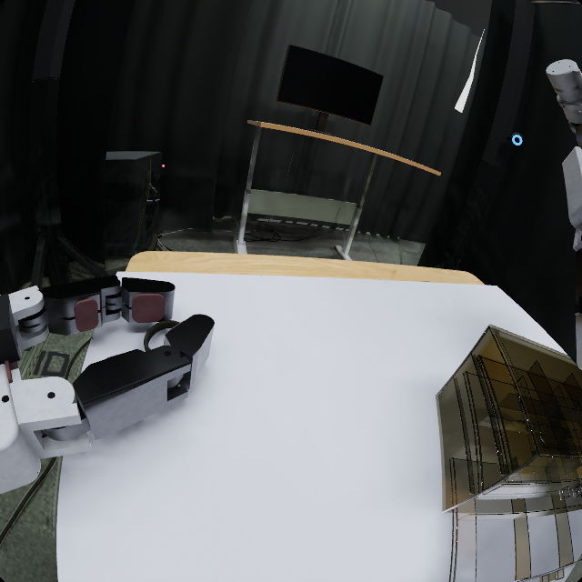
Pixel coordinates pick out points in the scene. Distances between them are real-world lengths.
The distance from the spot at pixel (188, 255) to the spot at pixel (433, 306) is 15.8 inches.
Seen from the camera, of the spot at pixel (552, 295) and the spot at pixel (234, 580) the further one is the spot at pixel (552, 295).
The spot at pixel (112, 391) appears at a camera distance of 4.9 inches.
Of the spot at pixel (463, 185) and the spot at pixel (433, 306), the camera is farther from the spot at pixel (463, 185).
